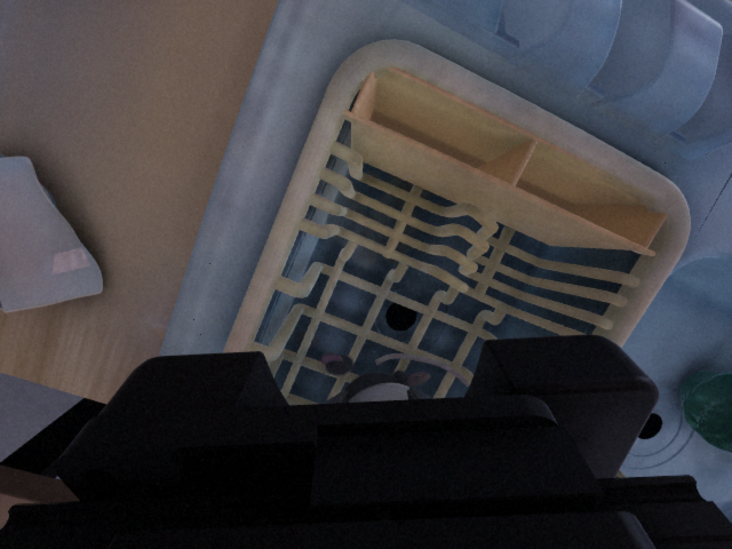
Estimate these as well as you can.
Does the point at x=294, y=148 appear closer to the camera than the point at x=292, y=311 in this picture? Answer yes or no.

yes

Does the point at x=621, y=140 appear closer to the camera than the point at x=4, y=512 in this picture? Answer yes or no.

yes

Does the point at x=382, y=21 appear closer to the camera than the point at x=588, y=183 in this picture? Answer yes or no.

yes

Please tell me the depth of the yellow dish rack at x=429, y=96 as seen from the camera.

10.6 cm

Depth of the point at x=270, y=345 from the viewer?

12.1 cm

